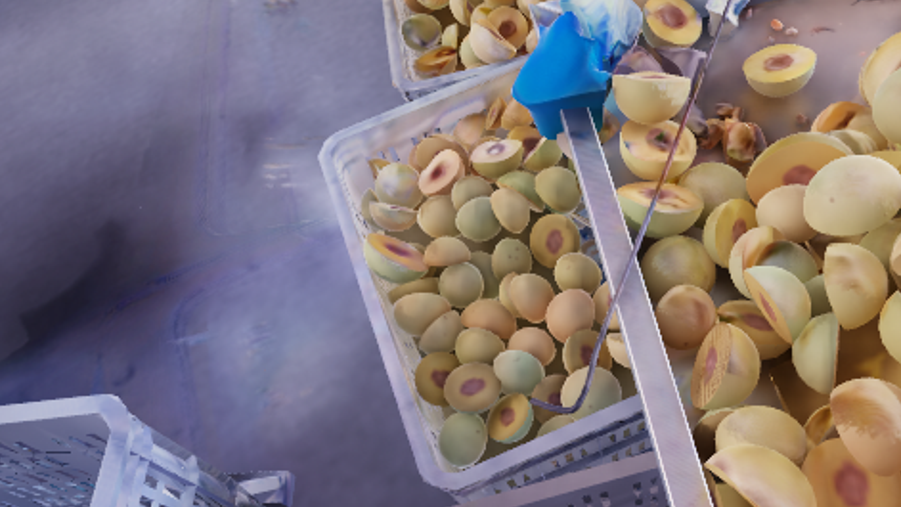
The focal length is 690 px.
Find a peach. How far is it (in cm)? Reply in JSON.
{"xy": [771, 77], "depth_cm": 66.6}
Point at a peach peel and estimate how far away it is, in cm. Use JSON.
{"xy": [743, 150], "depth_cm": 64.1}
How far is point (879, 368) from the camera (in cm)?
49.9
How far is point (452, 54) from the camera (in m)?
1.048
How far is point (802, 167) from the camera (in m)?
0.558
